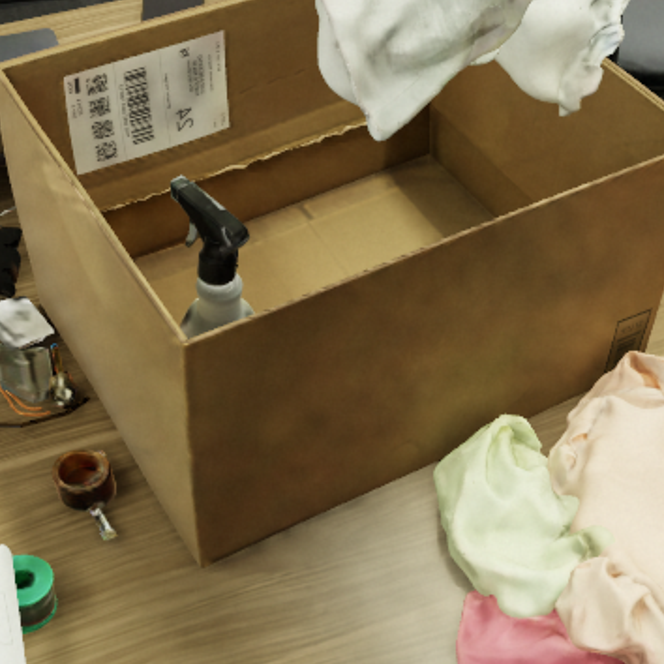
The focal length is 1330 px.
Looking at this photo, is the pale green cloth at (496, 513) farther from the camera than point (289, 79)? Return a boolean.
False
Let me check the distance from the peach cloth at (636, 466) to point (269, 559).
30.6cm.
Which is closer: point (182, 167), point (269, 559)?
Point (269, 559).
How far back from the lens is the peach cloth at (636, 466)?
106.7cm.
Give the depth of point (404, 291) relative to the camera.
98.2cm.
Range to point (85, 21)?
162.6cm.
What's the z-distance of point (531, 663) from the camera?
99.0cm.
